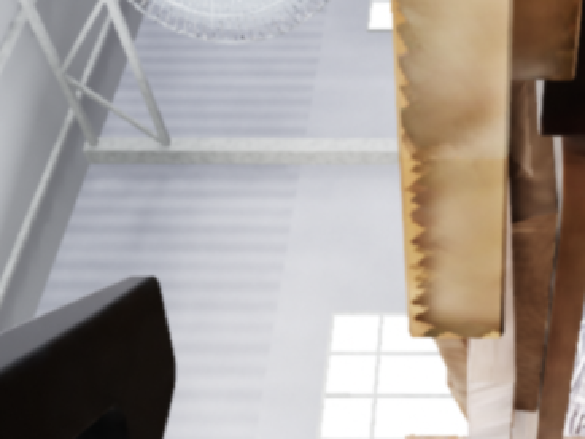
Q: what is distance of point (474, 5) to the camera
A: 157 mm
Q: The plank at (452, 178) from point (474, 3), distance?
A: 37 mm
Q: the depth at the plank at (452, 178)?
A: 178 mm
